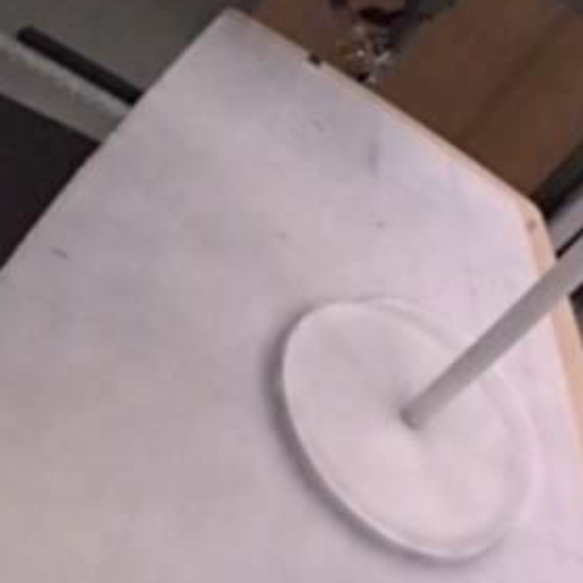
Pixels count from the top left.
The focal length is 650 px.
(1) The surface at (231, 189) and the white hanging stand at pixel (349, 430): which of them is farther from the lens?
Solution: the surface at (231, 189)
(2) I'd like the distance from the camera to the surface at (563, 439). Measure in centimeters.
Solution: around 55.3 cm
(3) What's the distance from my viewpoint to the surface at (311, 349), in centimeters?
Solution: around 43.5 cm
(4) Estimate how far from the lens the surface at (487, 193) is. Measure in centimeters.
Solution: around 86.6 cm
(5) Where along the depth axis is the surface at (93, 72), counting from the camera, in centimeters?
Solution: around 167.4 cm
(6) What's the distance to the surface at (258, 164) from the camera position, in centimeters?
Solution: around 58.4 cm
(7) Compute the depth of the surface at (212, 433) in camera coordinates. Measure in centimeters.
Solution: around 35.9 cm
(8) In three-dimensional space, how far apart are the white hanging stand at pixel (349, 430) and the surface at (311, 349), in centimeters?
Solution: around 6.4 cm
